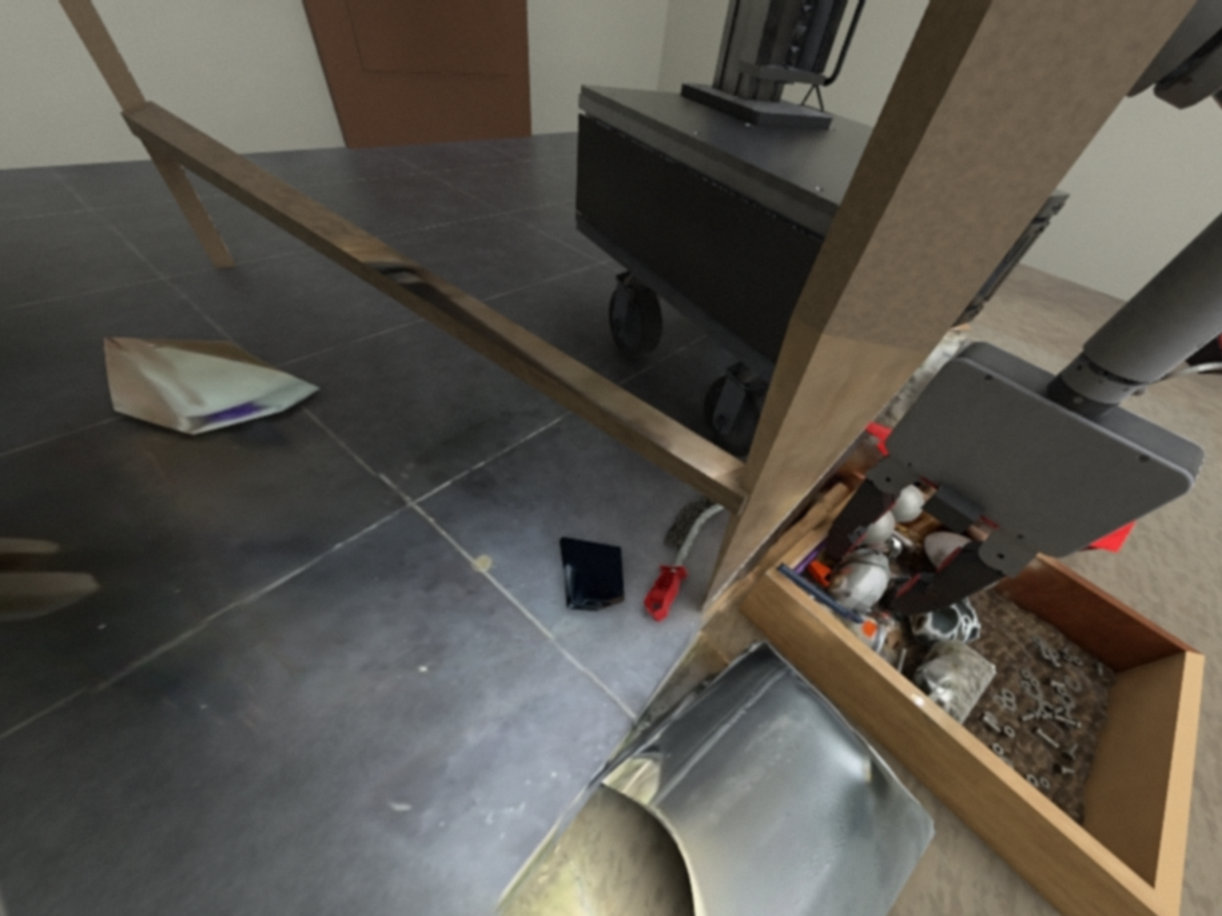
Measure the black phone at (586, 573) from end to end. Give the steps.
True size ≈ 7.8 cm
Opposite edges: (563, 575), (622, 571)
Size in pixels = √((622 - 563)² + (575 - 571)²) = 59 px
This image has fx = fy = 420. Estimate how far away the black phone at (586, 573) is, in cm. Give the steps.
Distance from the camera = focal length · true size / size in pixels = 420 · 7.8 / 59 = 55.5 cm
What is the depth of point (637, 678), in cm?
49.0
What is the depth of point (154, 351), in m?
0.688
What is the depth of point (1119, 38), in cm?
13.5
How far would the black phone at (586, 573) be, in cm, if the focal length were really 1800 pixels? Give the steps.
Distance from the camera = focal length · true size / size in pixels = 1800 · 7.8 / 59 = 238.0 cm
